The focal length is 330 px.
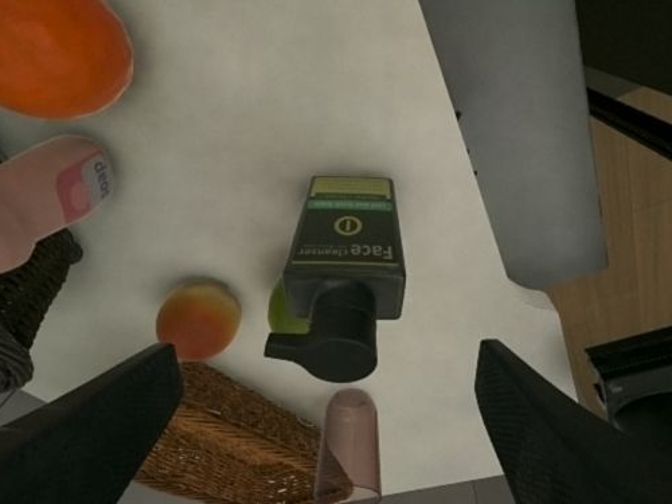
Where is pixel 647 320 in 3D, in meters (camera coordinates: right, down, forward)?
(1.394, 0.303, 1.383)

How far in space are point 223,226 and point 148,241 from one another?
2.64 inches

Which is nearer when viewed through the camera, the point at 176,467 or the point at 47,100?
the point at 47,100

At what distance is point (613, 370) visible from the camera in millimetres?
282

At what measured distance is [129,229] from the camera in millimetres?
288

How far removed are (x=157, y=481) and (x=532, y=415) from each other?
52.0 centimetres

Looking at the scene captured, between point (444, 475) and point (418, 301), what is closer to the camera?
point (418, 301)

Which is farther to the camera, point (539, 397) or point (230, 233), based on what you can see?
point (230, 233)

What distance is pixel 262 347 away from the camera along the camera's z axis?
1.246 feet

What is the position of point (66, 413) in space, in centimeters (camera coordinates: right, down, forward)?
(-5.9, 3.5, 8.5)

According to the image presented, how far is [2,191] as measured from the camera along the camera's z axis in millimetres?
183

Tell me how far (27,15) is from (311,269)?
0.513 ft

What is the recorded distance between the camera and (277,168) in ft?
0.790

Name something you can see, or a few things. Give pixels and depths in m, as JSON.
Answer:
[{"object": "dark pump bottle", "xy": [352, 234], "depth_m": 0.183}, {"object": "orange fruit", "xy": [67, 39], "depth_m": 0.152}, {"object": "clear pinkish cup", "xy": [352, 457], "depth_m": 0.355}, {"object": "pink bottle", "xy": [71, 182], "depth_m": 0.214}]

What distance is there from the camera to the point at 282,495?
0.527m

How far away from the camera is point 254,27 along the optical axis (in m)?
0.185

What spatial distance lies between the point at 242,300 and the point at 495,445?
270mm

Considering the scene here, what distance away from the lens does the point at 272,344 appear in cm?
14.0
